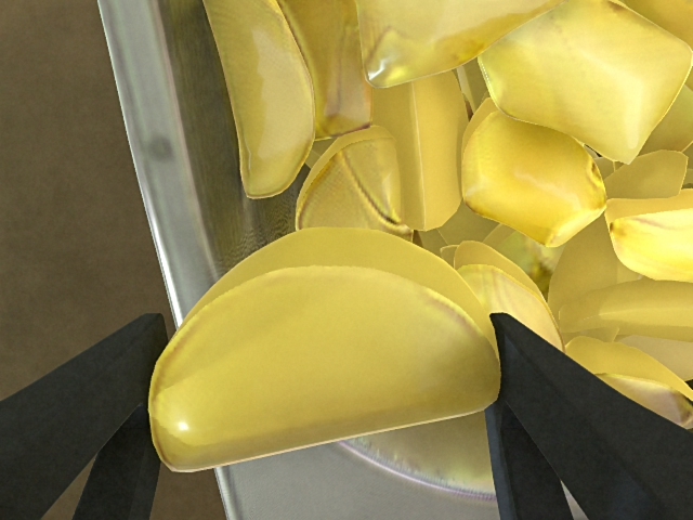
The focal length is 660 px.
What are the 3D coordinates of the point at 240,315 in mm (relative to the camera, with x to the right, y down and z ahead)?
(-15, 8, 92)

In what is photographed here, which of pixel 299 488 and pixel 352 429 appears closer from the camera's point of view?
pixel 352 429

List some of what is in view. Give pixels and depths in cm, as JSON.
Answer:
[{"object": "potato wedge", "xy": [401, 349], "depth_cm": 9.1}]

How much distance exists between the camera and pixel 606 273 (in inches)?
6.68

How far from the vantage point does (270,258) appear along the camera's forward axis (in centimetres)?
9.5

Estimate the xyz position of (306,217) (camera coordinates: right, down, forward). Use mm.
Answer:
(-10, -11, 166)

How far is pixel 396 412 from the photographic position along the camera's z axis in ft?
0.307

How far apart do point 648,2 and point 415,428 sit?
0.370 feet

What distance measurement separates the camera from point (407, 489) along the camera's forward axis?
0.493 ft

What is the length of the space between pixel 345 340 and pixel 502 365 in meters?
0.023

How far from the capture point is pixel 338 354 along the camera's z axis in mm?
91

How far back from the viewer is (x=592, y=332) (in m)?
0.175

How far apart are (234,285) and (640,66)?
0.337ft

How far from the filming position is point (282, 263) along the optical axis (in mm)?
93

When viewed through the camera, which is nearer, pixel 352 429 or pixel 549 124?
pixel 352 429

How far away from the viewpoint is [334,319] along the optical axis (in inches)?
3.59

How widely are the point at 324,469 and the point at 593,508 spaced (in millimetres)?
93
